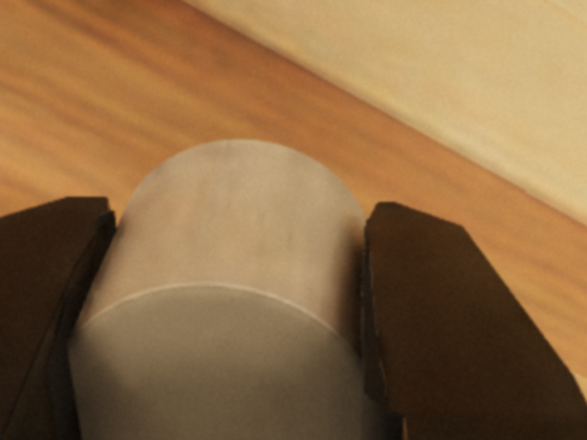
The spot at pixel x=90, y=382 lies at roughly 0.079m from the camera.
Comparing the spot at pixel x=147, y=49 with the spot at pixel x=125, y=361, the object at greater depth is the spot at pixel x=147, y=49.
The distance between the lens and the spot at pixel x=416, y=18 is 0.161m.
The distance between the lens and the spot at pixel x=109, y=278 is 0.082m.
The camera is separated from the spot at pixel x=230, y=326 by 0.076m.
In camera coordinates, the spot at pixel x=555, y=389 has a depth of 0.063m.
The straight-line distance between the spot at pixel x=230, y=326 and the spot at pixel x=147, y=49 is 0.100m.
